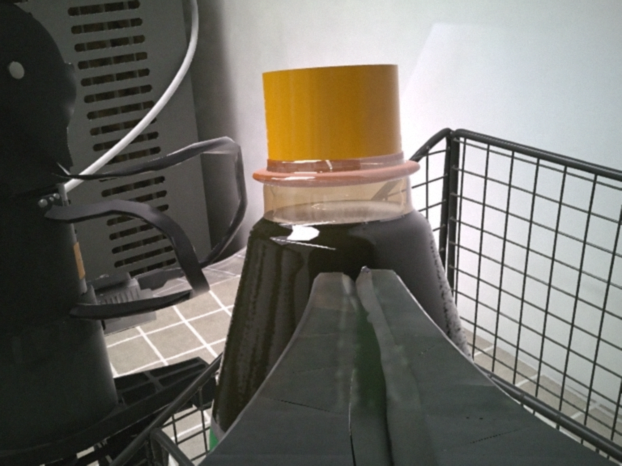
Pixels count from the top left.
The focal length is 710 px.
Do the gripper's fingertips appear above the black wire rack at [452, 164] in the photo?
no

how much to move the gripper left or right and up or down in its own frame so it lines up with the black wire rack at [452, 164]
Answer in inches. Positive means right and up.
[2.3, -2.2]

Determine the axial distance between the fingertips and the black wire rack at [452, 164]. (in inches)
8.1

